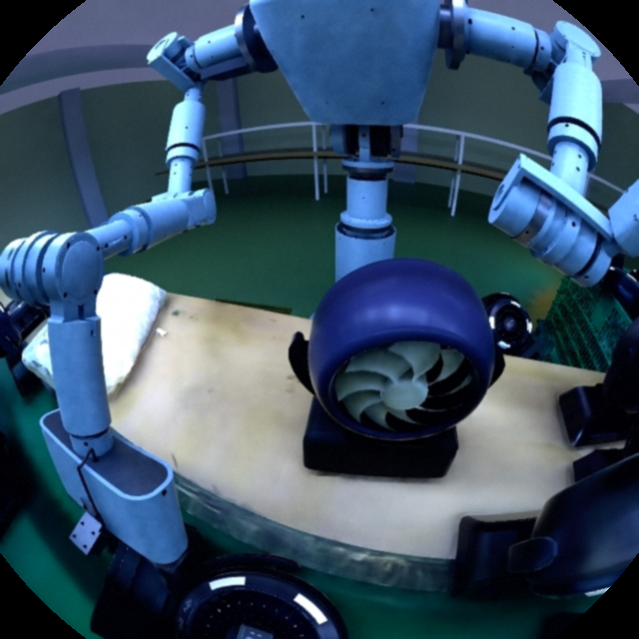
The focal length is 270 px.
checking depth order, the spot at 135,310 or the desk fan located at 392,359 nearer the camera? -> the desk fan located at 392,359
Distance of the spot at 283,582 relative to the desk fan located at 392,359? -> 24.5 centimeters
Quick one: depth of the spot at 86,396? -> 12.8 centimeters
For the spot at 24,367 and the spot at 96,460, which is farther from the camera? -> the spot at 24,367
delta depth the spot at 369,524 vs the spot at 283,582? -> 9.7 centimeters
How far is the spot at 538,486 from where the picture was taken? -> 26.3 centimeters
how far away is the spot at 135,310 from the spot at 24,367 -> 37.7 centimeters
